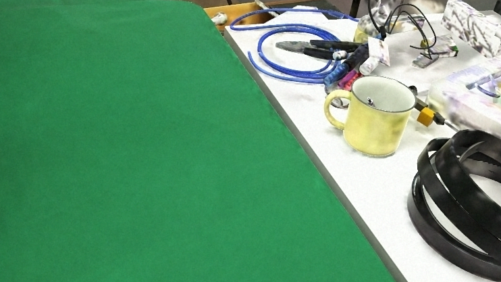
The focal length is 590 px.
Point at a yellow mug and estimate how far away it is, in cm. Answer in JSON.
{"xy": [368, 126], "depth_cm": 83.2}
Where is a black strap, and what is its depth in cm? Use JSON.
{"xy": [456, 257], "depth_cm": 69.8}
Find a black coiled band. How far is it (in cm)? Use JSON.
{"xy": [497, 215], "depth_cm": 65.9}
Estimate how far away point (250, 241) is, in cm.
65.7
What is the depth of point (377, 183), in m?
0.812
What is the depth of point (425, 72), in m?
1.104
